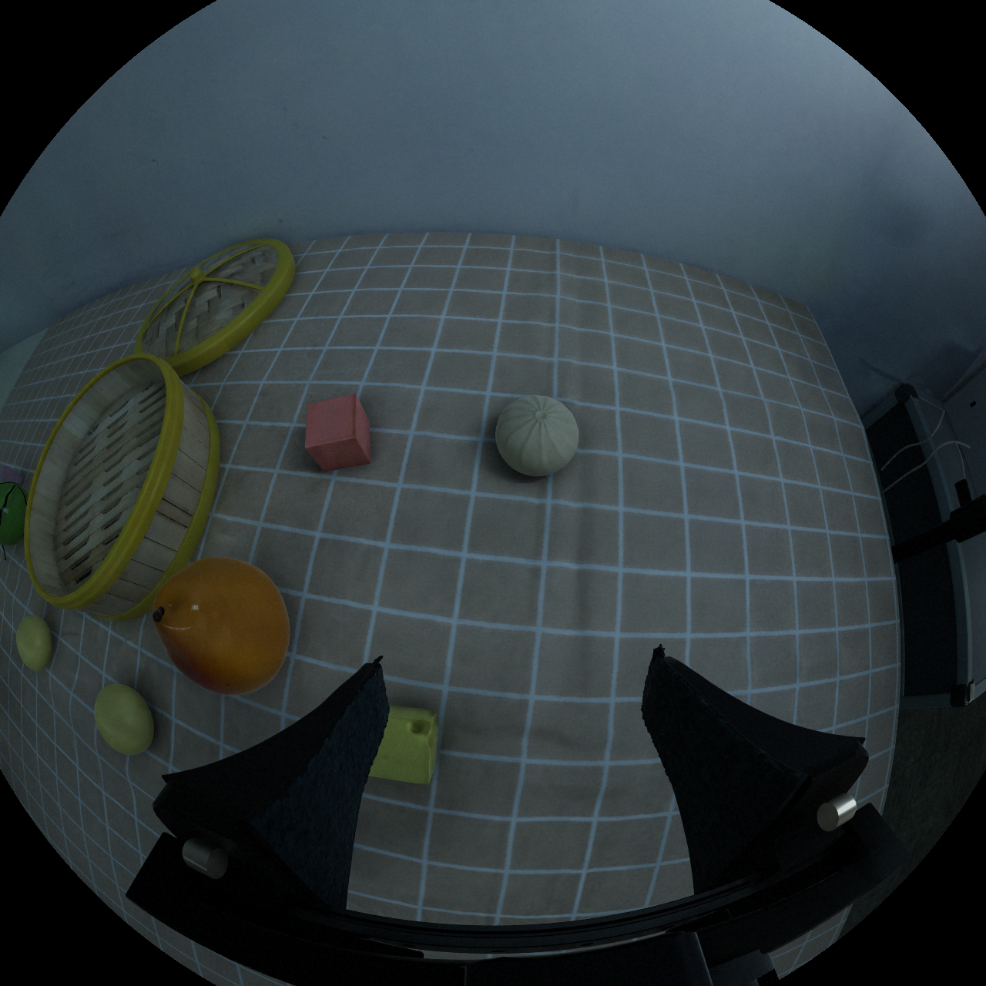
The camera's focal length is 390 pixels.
Q1. How far are the pincers' tips from the steamer lid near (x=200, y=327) (centimetres)?
A1. 40.7 centimeters

Q2. Identify whether the end effector should move up or down in the wrist image to point at the white bun near (x=522, y=437).
A2. Up

Q3. What is the Euclidean distance from the gripper fingertips to the pink cube near (x=327, y=418) (centimetres)?
A3. 19.1 centimeters

Q4. Figure out if the end effector must move up or down in its own image frame to point at the steamer basket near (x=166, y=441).
A4. Up

Q5. Which is closer to the manipulator's fingertips, the point at (x=380, y=296) or the orange fruit near (x=194, y=608)?
A5. The orange fruit near (x=194, y=608)

